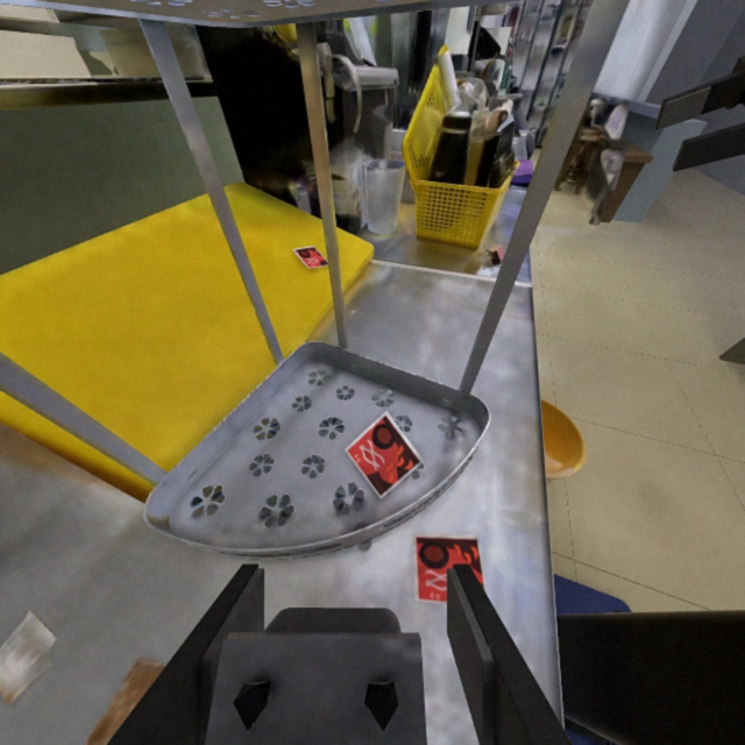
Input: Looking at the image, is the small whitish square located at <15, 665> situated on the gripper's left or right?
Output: left
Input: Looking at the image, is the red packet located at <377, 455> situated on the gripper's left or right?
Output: right
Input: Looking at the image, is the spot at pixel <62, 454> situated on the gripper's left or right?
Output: left
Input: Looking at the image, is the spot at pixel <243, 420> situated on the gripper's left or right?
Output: left
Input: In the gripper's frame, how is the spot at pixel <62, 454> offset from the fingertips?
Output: left 27.9 cm, up 2.0 cm and forward 13.9 cm
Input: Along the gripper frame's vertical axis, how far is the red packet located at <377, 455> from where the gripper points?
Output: up 1.6 cm
